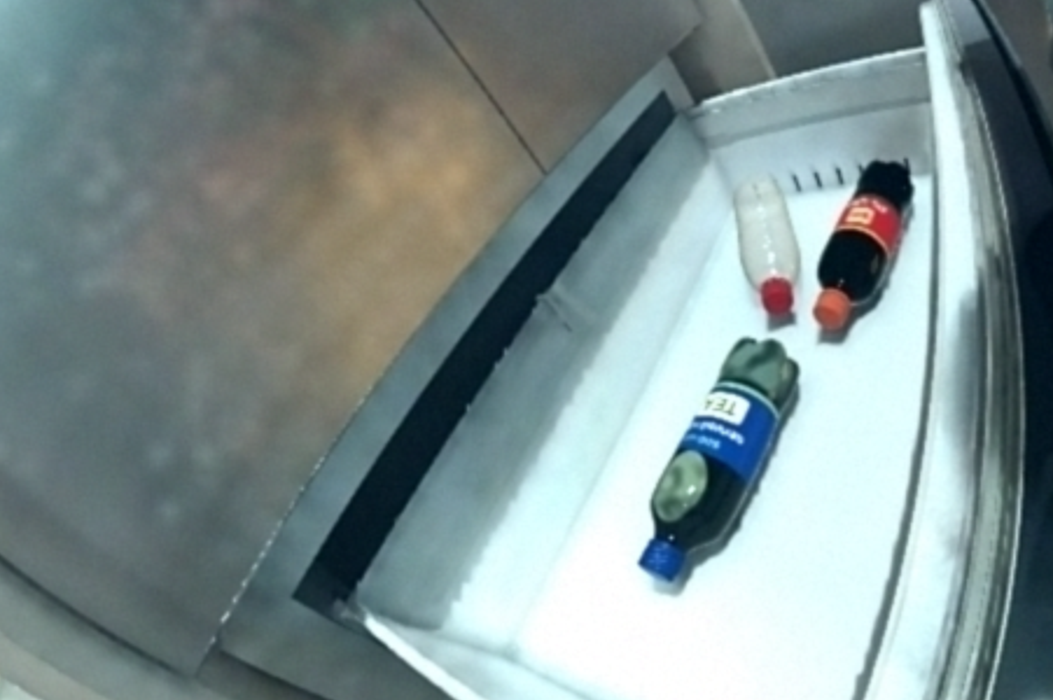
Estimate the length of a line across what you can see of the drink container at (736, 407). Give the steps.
Actual size ≈ 6.0 cm
Opposite edges: (689, 426), (760, 462)
Size in the image = √((760 − 689)² + (462 − 426)²) = 80 px
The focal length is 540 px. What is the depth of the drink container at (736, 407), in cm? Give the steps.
Distance = focal length × actual size ÷ size in the image = 540 × 6.0 ÷ 80 = 40.5 cm
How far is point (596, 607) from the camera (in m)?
0.410
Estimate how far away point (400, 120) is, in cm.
29.1
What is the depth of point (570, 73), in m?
0.399
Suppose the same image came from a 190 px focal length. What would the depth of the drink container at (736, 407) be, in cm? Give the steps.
Distance = focal length × actual size ÷ size in the image = 190 × 6.0 ÷ 80 = 14.2 cm
